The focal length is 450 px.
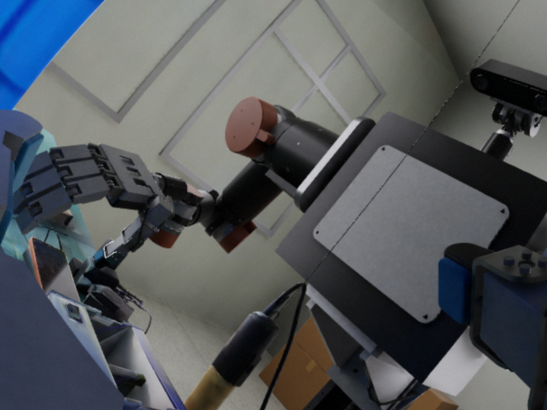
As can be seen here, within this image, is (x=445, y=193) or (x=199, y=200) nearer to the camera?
(x=445, y=193)

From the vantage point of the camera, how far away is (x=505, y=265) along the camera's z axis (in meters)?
0.129

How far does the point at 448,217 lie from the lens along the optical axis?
1.746 feet

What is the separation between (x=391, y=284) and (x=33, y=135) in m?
0.474

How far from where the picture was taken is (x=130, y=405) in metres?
0.330

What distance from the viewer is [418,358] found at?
1.564 ft

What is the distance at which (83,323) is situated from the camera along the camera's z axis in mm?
382

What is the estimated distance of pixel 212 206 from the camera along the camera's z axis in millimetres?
1086

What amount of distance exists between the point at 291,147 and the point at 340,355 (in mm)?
376

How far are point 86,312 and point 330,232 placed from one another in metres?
0.350

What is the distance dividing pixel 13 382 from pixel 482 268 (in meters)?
0.140

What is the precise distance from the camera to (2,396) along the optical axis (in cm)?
4.6

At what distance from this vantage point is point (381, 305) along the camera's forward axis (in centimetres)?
53.6

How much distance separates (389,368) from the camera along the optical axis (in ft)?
1.966

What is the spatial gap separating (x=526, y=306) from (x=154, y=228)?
65.8 cm

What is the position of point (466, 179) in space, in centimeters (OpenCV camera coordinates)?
(24.8, -3.1, 54.5)

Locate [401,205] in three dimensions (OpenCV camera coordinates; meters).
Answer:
(0.169, 0.002, 0.581)

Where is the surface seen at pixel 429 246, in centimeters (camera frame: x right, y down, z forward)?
(19.1, 5.3, 53.0)

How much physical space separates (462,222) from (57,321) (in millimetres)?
523
